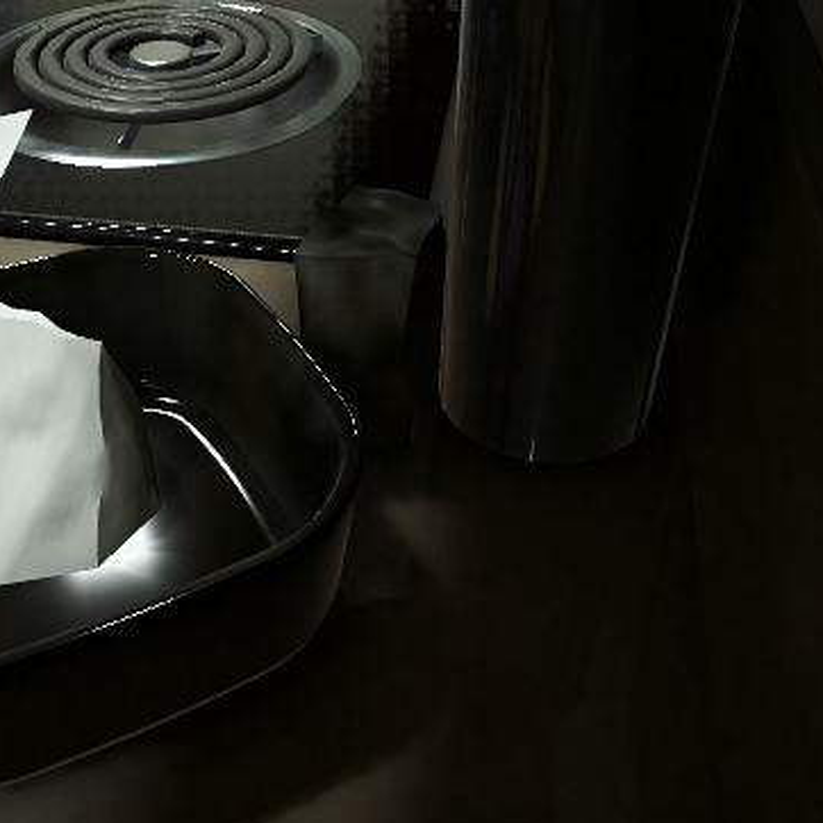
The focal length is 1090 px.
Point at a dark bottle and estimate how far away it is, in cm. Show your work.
Pixel: (528, 380)
Edge pixels: (448, 220), (688, 234)
Size in pixels = √((688 − 448)² + (234 − 220)²) = 240 px
Actual size ≈ 6.1 cm
Distance from the camera = focal length × actual size / size in pixels = 1090 × 6.1 / 240 = 27.7 cm
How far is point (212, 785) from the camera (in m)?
0.231
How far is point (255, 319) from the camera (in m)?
0.283
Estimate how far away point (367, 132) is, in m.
0.466
